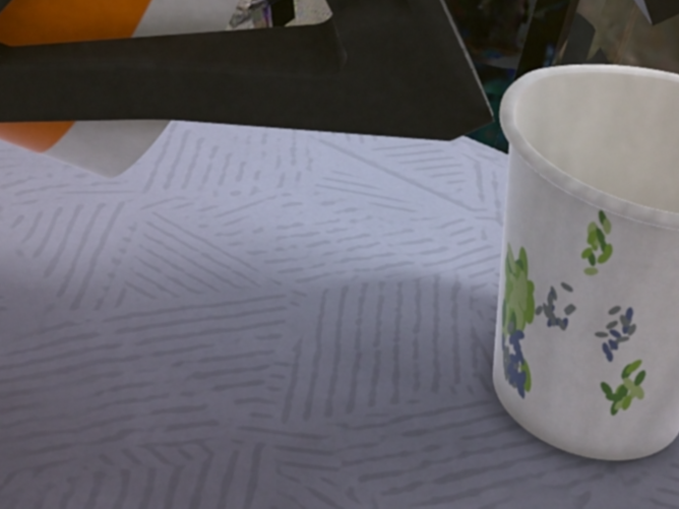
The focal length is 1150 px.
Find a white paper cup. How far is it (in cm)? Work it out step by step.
Location: (616, 157)
Edge pixels: (654, 452), (665, 72)
Size in pixels = sqrt((665 - 654)^2 + (452 - 72)^2) = 380 px
True size: about 9.6 cm
Distance = focal length * true size / size in pixels = 1150 * 9.6 / 380 = 29.1 cm
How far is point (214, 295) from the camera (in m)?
0.320
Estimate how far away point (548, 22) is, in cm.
100.5
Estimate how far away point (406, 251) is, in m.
0.351
